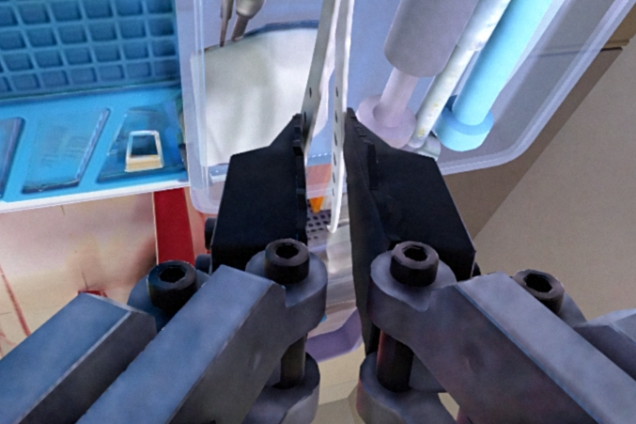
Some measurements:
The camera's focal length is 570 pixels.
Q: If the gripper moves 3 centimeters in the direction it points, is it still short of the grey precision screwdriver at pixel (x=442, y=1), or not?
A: no
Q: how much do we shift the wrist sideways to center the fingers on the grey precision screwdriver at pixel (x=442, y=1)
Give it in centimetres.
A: right by 3 centimeters
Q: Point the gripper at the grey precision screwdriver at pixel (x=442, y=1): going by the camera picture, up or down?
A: up
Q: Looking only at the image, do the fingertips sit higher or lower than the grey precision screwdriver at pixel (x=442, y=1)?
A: lower
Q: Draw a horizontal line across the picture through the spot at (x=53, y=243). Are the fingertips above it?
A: yes
